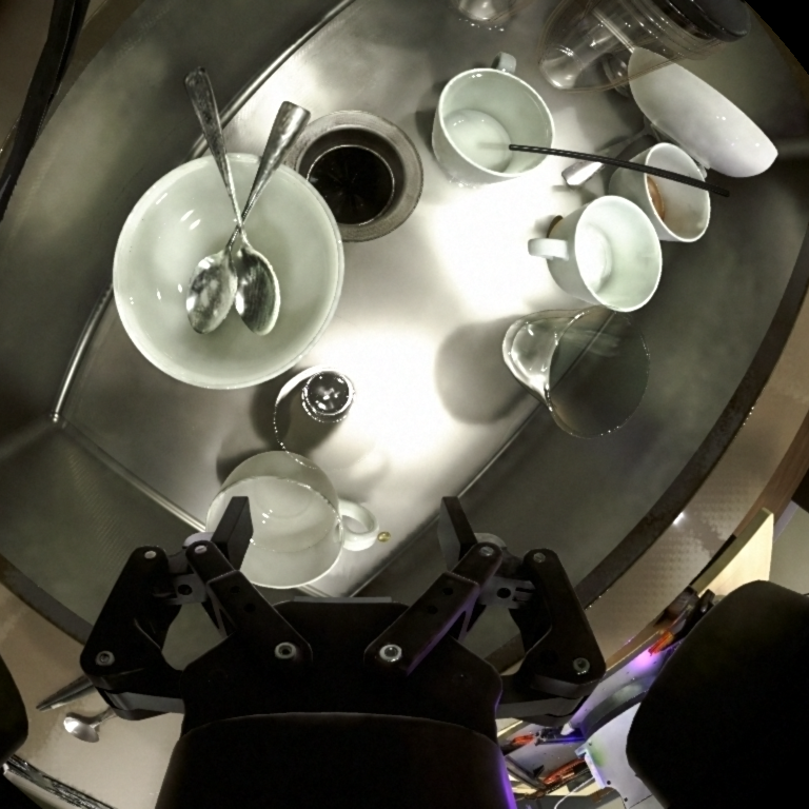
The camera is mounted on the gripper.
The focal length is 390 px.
How far ahead of your fingertips is the clear glass at x=589, y=362, counting only the way the gripper faces? Spell it out. -> one hundred twelve millimetres
How far forward must the end effector still travel before its fingertips draw even with the small glass at x=337, y=412? Spell it out. -> one hundred forty-nine millimetres
What three-part shift, in the hand's frame, reaches the white mug at x=466, y=102? Spell it out. -> eighty-three millimetres to the right, then two hundred thirty-seven millimetres up, then one hundred millimetres forward
